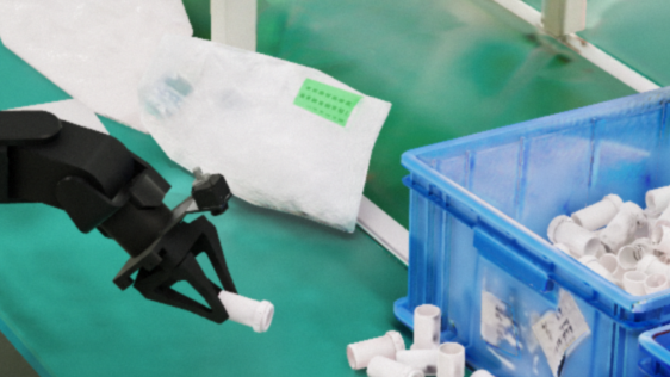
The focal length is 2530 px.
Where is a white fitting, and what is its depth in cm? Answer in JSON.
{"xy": [240, 307], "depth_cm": 234.7}
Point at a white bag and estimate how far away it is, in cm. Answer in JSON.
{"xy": [66, 24], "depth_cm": 307.2}
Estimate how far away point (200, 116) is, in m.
2.699
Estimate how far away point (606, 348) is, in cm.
220.3
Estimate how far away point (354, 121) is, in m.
2.656
